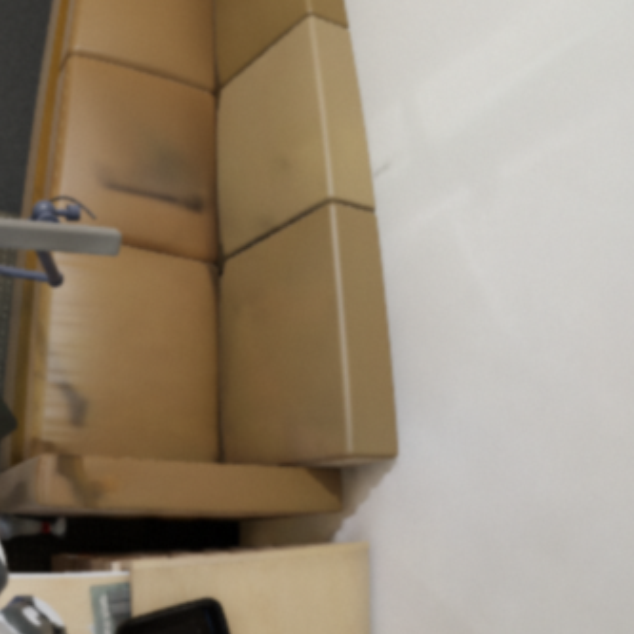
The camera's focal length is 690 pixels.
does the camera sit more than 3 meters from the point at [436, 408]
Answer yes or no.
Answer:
no
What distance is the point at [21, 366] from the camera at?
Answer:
~1.60 meters
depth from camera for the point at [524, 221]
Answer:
~1.26 meters
